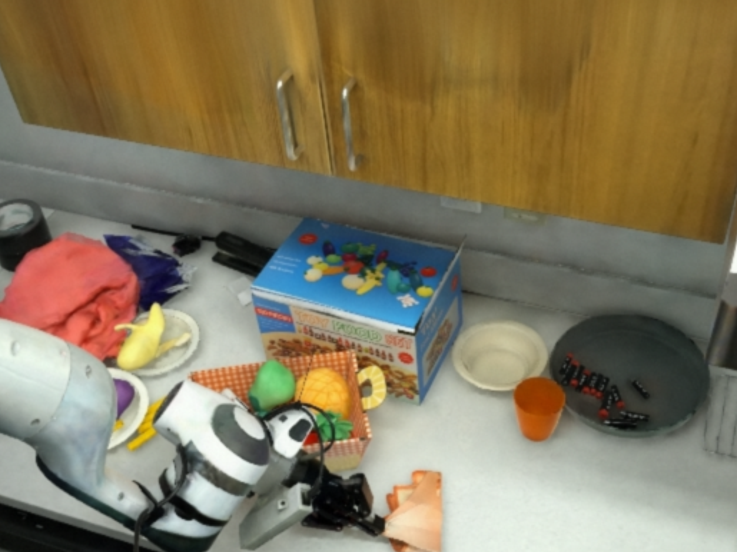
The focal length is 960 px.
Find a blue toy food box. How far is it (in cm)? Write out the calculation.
Pixel: (351, 299)
Edge pixels: (252, 299), (462, 321)
Apparent size = √((462 − 252)² + (321 − 299)²) = 211 px
True size ≈ 35.8 cm
Depth = focal length × true size / apparent size = 960 × 35.8 / 211 = 162.9 cm
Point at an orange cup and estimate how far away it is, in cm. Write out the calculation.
Pixel: (537, 395)
Edge pixels: (539, 376), (539, 441)
Apparent size = 441 − 376 = 65 px
True size ≈ 10.1 cm
Depth = focal length × true size / apparent size = 960 × 10.1 / 65 = 149.2 cm
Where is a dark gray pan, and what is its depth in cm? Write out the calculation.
Pixel: (617, 353)
Edge pixels: (549, 376), (709, 376)
Apparent size = 709 − 549 = 160 px
True size ≈ 25.1 cm
Depth = focal length × true size / apparent size = 960 × 25.1 / 160 = 150.6 cm
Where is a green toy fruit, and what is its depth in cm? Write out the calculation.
Pixel: (278, 389)
Edge pixels: (247, 396), (293, 373)
Apparent size = √((293 − 247)² + (396 − 373)²) = 51 px
True size ≈ 7.9 cm
Depth = focal length × true size / apparent size = 960 × 7.9 / 51 = 148.7 cm
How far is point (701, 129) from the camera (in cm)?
95.3
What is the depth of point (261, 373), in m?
1.477
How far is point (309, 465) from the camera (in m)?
1.271
